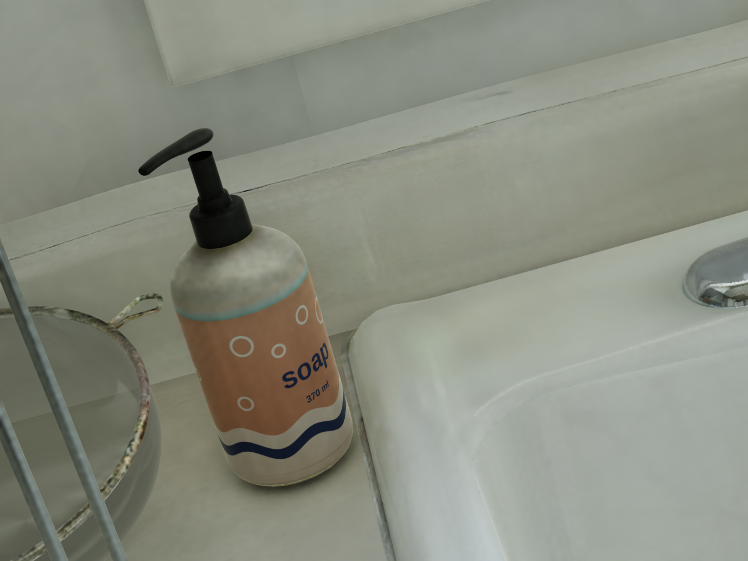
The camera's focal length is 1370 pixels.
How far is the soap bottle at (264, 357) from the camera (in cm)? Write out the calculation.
Physical size ≈ 16.9 cm
Edge pixels: (196, 153), (305, 480)
Size in pixels = √((305 - 196)² + (480 - 153)²) = 345 px
Depth = focal length · physical size / size in pixels = 1370 · 16.9 / 345 = 67.1 cm
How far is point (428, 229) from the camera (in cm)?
81.2
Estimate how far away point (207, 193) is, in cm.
63.4
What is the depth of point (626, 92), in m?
0.802
